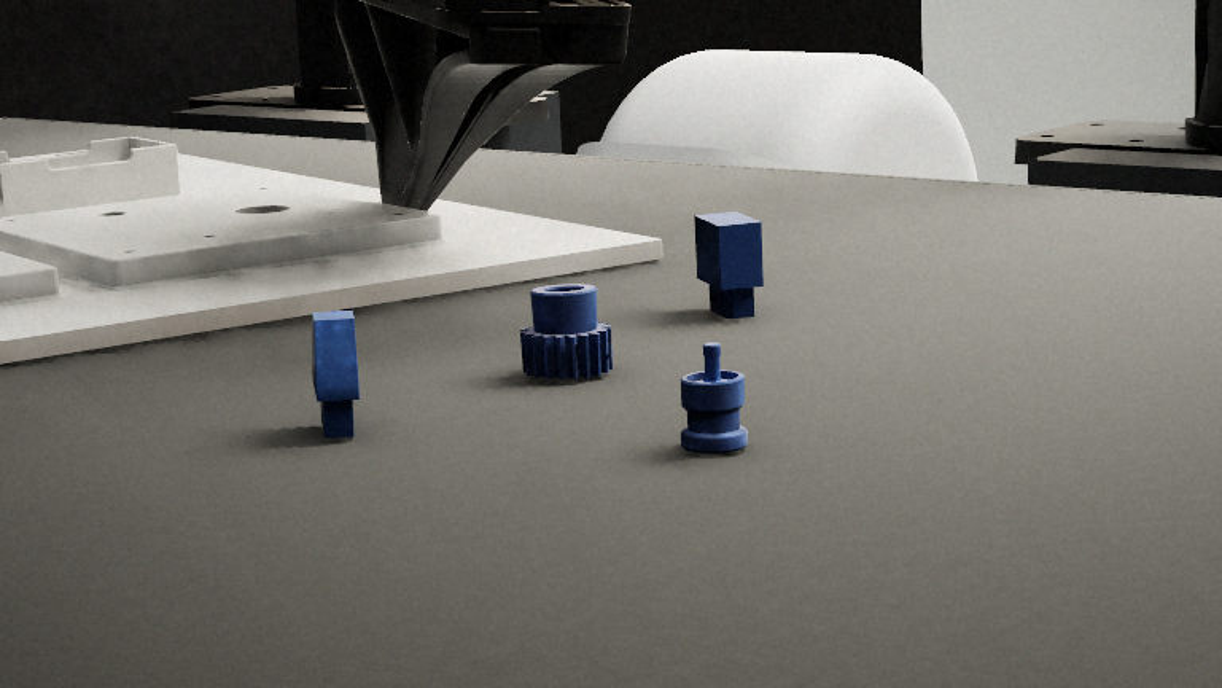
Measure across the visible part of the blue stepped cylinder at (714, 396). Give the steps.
True size ≈ 2.3 cm
Edge pixels: (714, 342), (714, 453)
Size in the image = 453 − 342 = 111 px
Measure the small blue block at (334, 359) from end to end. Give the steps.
True size ≈ 2.8 cm
Edge pixels: (331, 312), (339, 437)
Size in the image = √((339 − 331)² + (437 − 312)²) = 125 px
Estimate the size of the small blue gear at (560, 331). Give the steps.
True size ≈ 2.2 cm
Edge pixels: (520, 331), (610, 331)
Size in the image = 610 − 520 = 90 px
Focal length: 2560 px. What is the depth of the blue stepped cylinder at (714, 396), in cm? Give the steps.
Depth = focal length × true size ÷ size in the image = 2560 × 2.3 ÷ 111 = 53.0 cm
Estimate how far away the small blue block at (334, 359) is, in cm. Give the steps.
Depth = focal length × true size ÷ size in the image = 2560 × 2.8 ÷ 125 = 57.3 cm
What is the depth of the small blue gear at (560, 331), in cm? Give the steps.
Depth = focal length × true size ÷ size in the image = 2560 × 2.2 ÷ 90 = 62.6 cm
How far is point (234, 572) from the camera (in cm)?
46.4
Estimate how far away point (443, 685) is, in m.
0.40
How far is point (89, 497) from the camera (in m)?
0.52
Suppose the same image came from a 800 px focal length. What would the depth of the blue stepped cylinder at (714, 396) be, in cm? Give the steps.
Depth = focal length × true size ÷ size in the image = 800 × 2.3 ÷ 111 = 16.6 cm
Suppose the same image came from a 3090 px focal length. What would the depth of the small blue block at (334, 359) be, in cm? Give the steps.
Depth = focal length × true size ÷ size in the image = 3090 × 2.8 ÷ 125 = 69.2 cm
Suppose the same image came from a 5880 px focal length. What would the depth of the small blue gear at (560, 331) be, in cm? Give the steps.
Depth = focal length × true size ÷ size in the image = 5880 × 2.2 ÷ 90 = 143.7 cm
